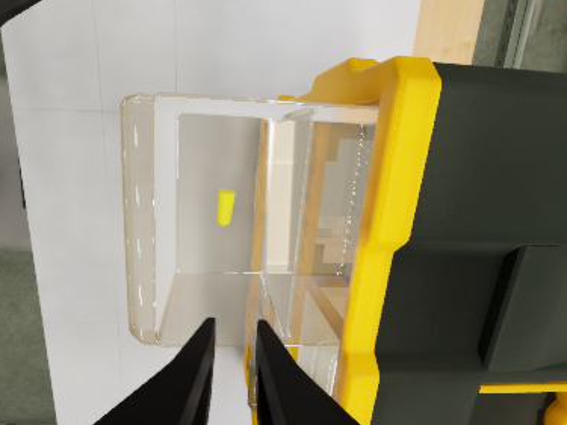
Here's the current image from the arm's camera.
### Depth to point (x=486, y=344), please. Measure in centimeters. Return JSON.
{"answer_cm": 16.7}

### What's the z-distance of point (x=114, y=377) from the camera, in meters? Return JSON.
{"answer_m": 0.453}

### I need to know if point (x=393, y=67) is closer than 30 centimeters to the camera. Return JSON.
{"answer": true}

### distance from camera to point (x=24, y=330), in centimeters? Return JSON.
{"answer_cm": 99.1}

